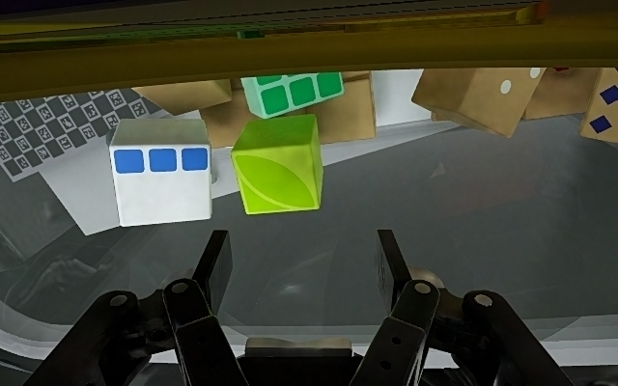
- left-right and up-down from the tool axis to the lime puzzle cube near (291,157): Left by 0.9 centimeters and up by 1.3 centimeters
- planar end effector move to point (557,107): Right by 20.5 centimeters and up by 3.3 centimeters
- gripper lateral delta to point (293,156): Left by 0.8 centimeters
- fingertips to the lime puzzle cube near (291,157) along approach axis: 8.1 centimeters
